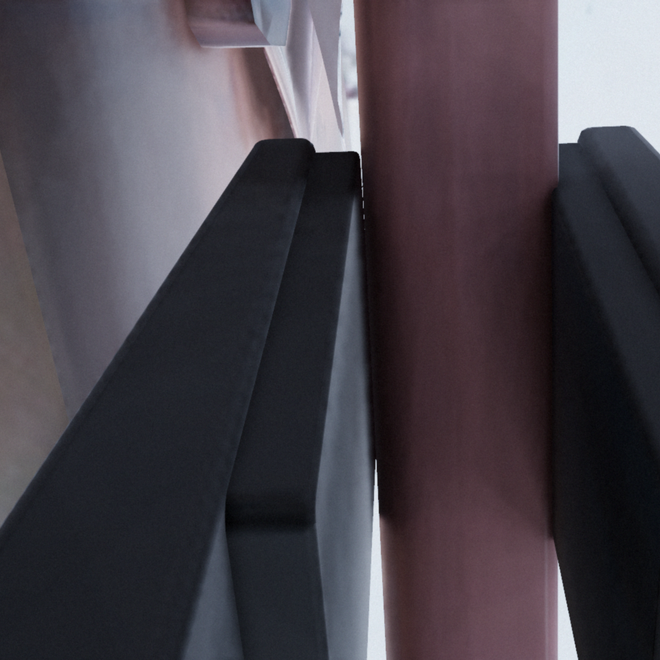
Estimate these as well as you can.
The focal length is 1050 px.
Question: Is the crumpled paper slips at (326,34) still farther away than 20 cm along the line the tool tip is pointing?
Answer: No.

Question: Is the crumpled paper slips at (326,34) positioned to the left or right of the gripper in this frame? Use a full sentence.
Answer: The lateral correction needed for the crumpled paper slips at (326,34) is to the left.

